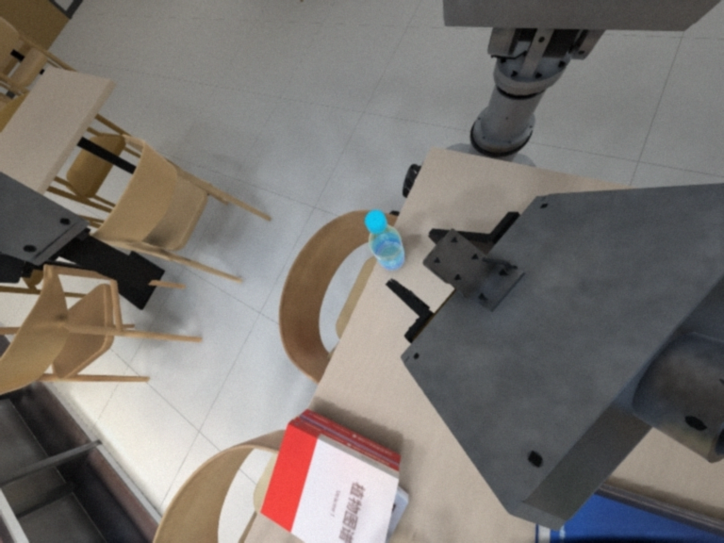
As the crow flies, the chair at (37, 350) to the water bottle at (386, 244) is 150.6cm.
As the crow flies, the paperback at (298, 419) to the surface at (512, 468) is 45.5cm.
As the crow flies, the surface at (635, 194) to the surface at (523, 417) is 11.3cm.
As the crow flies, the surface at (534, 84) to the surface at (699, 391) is 56.4cm.
